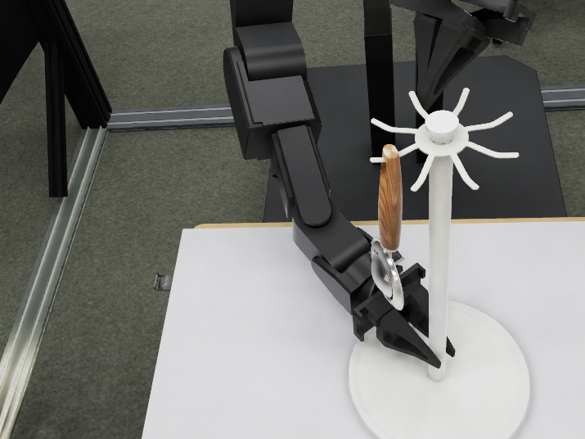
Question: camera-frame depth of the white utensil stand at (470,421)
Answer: 843 millimetres

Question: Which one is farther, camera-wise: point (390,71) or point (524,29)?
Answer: Point (390,71)

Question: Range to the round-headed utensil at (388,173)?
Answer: 574 millimetres

